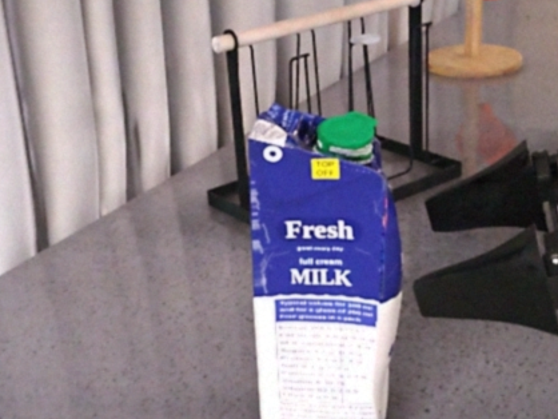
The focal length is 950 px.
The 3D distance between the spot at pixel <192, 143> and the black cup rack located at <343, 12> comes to 25.2 cm.
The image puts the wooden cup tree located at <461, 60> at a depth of 130.3 cm.
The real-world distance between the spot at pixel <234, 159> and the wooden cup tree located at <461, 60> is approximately 42.0 cm.
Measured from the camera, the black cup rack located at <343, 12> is 87.7 cm away.
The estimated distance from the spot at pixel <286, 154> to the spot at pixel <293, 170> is 1.0 cm.
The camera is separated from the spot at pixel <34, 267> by 82.4 cm.
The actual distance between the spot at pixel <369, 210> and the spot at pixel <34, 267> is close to 41.7 cm.
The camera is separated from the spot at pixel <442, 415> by 59.6 cm.
